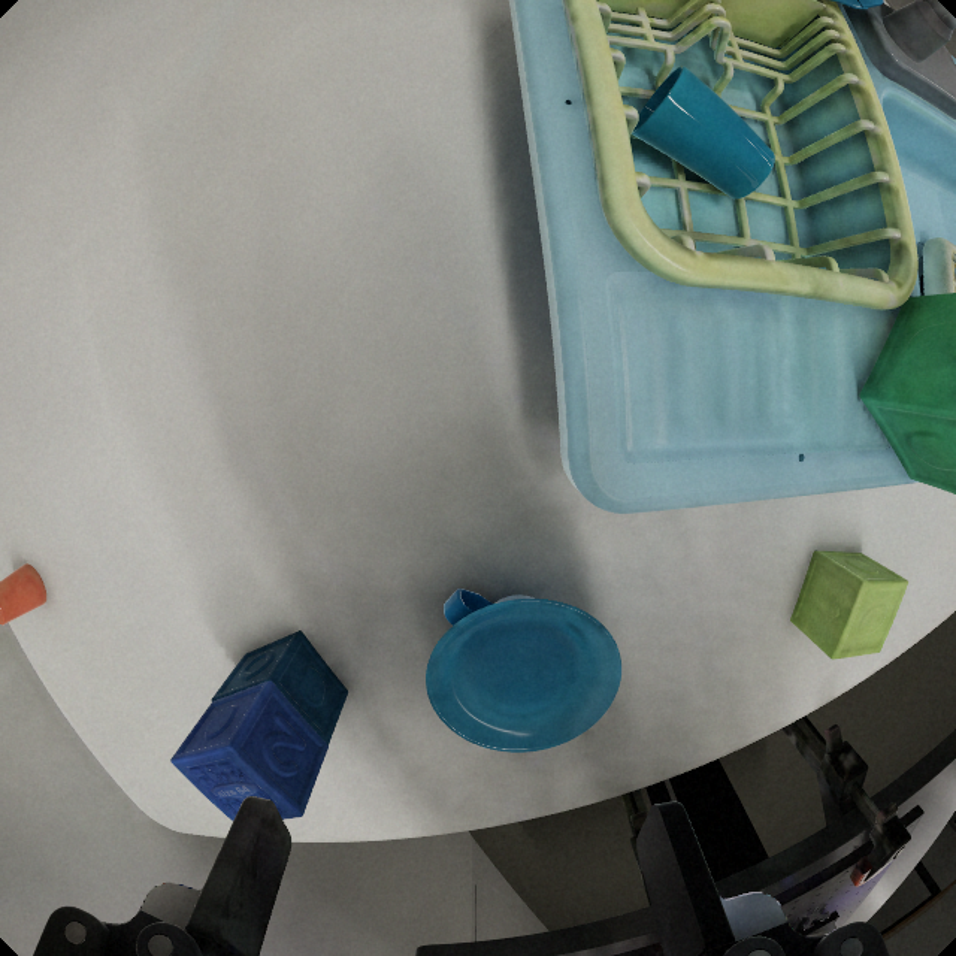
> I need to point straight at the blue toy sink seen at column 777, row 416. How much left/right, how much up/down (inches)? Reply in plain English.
Correction is 4.1 inches right and 3.3 inches up.
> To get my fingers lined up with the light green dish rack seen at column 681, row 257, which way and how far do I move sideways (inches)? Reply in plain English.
2.4 inches right or so.
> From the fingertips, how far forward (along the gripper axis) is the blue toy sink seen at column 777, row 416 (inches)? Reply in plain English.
2.5 inches in the pointing direction.
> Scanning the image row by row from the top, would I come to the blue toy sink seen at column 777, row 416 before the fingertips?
Yes.
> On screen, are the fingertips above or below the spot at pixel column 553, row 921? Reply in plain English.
The fingertips appear above the spot at pixel column 553, row 921 in the 2D image.
